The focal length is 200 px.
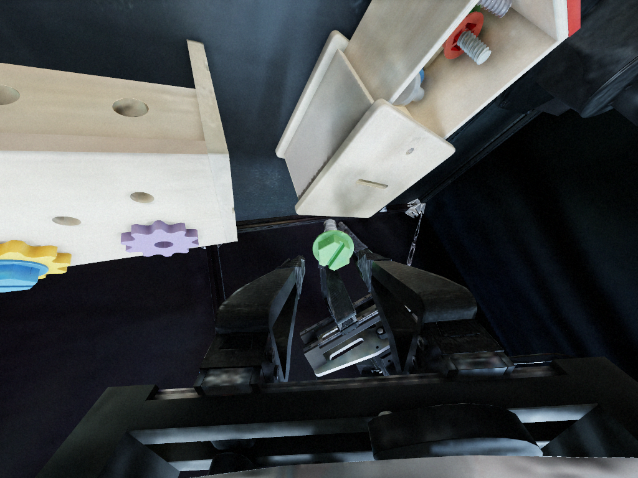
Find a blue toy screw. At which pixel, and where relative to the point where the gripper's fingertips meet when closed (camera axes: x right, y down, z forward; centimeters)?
(17, 270), offset (-21.4, 0.8, -1.4)

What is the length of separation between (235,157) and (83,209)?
0.18m

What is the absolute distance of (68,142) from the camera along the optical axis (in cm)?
9.6

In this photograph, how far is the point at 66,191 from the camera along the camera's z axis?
11.1cm

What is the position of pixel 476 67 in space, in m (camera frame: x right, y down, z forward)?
(0.157, -0.171, 0.197)

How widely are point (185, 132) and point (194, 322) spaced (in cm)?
33.1

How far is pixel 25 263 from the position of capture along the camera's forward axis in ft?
0.45

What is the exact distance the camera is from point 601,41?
0.20m

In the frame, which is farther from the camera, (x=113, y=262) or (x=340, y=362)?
(x=113, y=262)

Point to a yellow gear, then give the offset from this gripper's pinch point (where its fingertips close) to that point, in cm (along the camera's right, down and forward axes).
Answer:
[45,257], offset (-20.3, 0.0, -0.8)

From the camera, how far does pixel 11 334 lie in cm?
27.1

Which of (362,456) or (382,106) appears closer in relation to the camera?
(362,456)

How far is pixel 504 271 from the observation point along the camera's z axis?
0.47 m

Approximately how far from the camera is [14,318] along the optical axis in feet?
0.91

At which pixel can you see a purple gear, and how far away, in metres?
[141, 236], 0.152 metres

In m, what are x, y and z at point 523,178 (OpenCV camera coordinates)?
(0.434, -0.128, 0.418)

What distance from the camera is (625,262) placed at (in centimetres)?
33.8

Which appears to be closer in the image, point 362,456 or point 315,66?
point 362,456

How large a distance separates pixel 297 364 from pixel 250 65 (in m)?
0.43

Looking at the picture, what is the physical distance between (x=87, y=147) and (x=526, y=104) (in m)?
0.52
